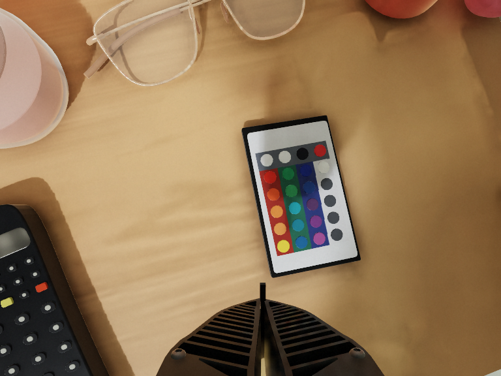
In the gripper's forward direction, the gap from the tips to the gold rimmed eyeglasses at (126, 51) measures 6.5 centimetres.
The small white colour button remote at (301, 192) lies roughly 9.3 centimetres from the fingertips.
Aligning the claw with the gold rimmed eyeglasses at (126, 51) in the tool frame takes 7.6 centimetres to the left and 13.4 centimetres up.
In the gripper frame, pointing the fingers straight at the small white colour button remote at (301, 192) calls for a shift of 2.6 centimetres to the right and 5.2 centimetres up.
